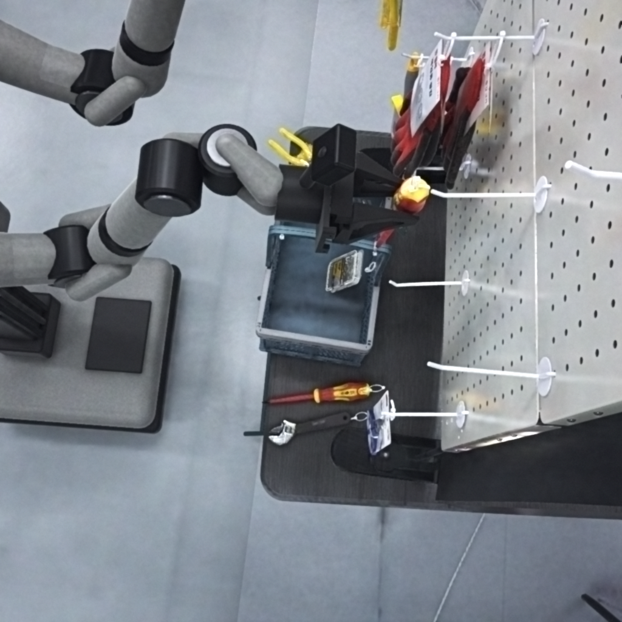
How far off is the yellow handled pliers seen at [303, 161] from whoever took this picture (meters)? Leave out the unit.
1.38
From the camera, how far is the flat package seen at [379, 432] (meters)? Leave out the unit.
1.02
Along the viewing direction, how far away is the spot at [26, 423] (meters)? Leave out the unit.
1.84
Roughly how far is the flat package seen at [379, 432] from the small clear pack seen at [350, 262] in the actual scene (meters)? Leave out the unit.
0.36
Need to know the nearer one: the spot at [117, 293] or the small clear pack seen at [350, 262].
small clear pack seen at [350, 262]
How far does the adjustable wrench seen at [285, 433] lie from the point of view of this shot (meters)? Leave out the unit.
1.24
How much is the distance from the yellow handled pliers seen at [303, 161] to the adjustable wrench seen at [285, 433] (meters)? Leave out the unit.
0.55
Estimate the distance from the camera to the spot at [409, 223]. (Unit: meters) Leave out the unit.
0.69
